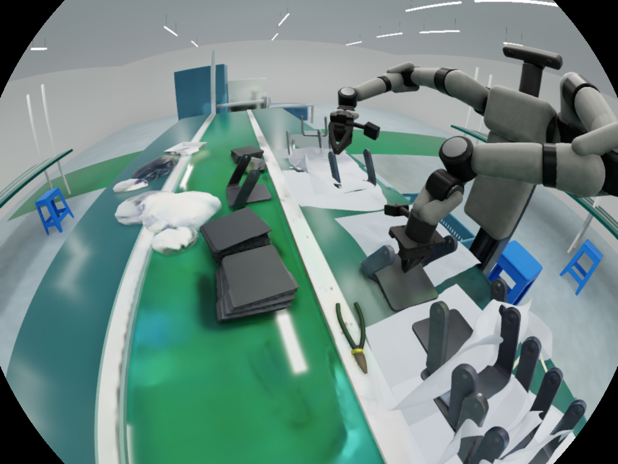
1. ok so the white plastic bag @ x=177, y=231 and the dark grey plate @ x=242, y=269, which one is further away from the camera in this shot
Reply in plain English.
Probably the white plastic bag.
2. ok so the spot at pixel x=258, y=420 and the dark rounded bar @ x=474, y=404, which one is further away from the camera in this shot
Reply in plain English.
Probably the spot at pixel x=258, y=420.
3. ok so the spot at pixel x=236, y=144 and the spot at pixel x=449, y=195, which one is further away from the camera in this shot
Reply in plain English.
Probably the spot at pixel x=236, y=144.
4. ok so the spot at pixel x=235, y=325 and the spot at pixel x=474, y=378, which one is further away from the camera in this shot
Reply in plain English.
Probably the spot at pixel x=235, y=325.
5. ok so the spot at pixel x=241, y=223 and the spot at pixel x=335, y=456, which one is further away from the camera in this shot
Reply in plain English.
Probably the spot at pixel x=241, y=223.
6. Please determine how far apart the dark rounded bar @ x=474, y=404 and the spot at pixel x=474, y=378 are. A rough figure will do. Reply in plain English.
Roughly 0.03 metres.
